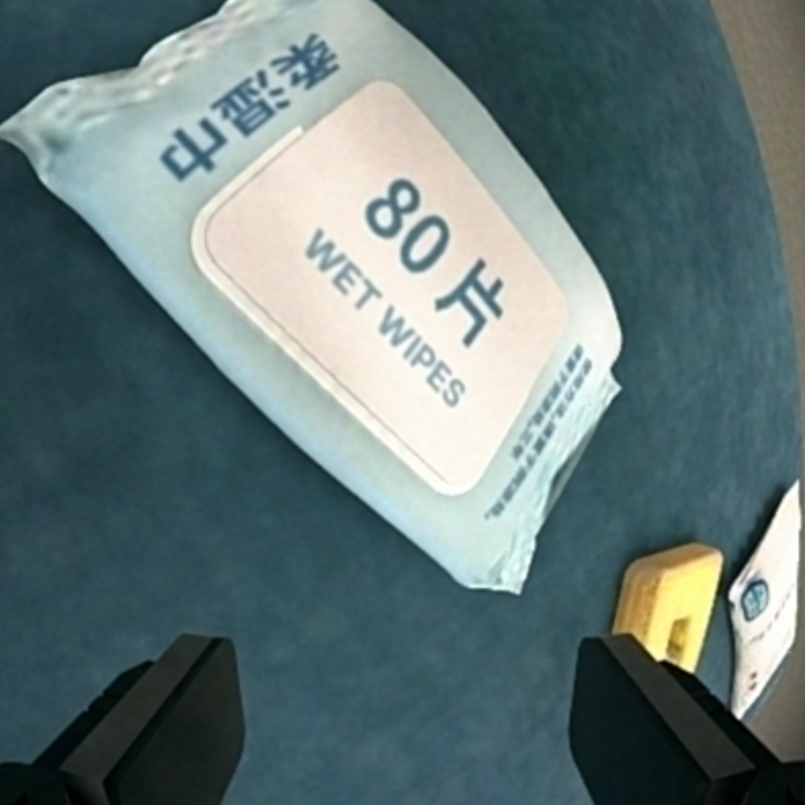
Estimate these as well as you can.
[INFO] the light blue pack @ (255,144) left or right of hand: left
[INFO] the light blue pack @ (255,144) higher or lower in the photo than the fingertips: higher
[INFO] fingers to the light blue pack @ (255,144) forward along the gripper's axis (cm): 4.4
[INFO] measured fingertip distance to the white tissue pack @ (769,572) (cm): 38.2
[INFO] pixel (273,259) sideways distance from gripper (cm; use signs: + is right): -2.8
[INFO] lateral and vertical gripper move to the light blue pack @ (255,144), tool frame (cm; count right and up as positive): -3.3, 9.9
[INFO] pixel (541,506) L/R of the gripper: right
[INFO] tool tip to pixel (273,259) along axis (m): 0.043
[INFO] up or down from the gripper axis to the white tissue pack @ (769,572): down
